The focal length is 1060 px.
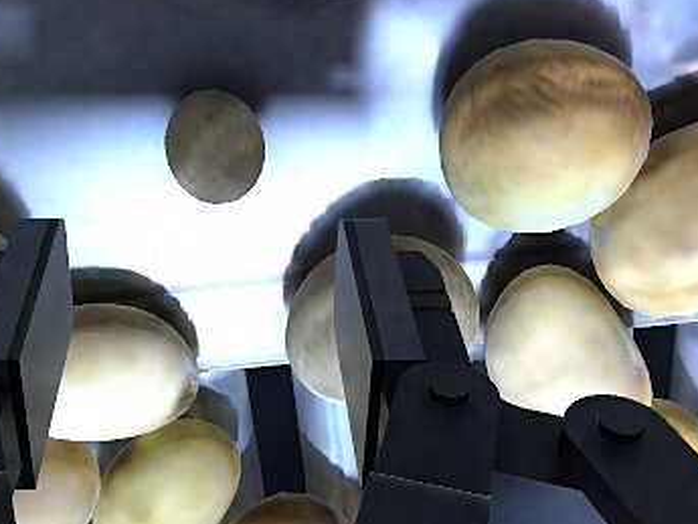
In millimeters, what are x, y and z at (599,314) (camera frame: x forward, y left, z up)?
(228, -51, -11)

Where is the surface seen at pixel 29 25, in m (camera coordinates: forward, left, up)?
(0.201, 0.062, 0.046)

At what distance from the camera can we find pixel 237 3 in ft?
0.665

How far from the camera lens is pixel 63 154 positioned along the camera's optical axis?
0.709ft

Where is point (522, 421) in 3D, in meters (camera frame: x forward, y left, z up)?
(0.131, -0.020, -0.019)

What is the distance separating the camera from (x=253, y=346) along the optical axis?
246 millimetres

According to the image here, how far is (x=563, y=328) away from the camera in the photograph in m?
0.225

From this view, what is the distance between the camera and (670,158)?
0.209 metres

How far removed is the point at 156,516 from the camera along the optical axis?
0.239 metres

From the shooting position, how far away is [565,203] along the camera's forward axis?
201 mm

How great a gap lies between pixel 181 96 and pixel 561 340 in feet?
0.303

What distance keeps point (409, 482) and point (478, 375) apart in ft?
0.083

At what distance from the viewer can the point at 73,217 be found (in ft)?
0.735

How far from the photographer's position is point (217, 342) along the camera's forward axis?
0.245 m
